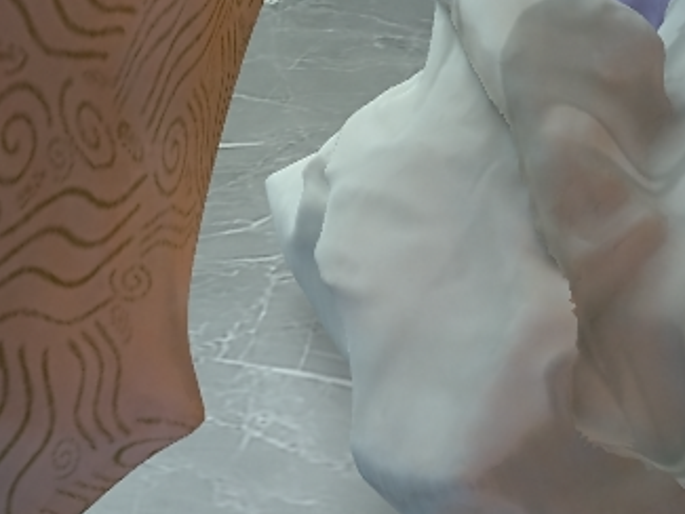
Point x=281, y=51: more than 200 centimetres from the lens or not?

No

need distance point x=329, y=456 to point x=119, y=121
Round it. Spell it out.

Thirty-three centimetres

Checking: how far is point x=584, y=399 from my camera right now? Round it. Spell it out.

Sixty-one centimetres

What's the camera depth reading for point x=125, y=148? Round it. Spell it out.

Thirty-five centimetres

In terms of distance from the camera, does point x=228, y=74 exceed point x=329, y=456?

No

